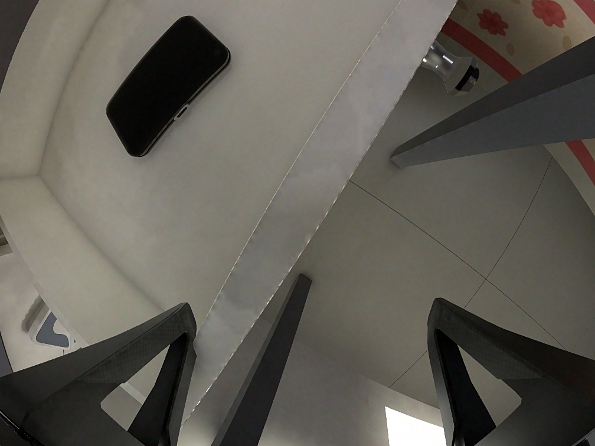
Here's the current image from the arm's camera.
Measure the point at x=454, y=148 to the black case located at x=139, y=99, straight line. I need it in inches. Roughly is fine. approximately 14 inches
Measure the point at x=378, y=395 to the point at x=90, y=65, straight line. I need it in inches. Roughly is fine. approximately 42 inches
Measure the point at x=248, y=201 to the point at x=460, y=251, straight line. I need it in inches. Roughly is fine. approximately 29 inches
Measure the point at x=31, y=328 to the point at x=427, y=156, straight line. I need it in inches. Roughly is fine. approximately 26 inches
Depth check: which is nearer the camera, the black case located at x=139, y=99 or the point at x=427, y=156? the black case located at x=139, y=99
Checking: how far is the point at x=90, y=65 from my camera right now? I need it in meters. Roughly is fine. approximately 0.18 meters
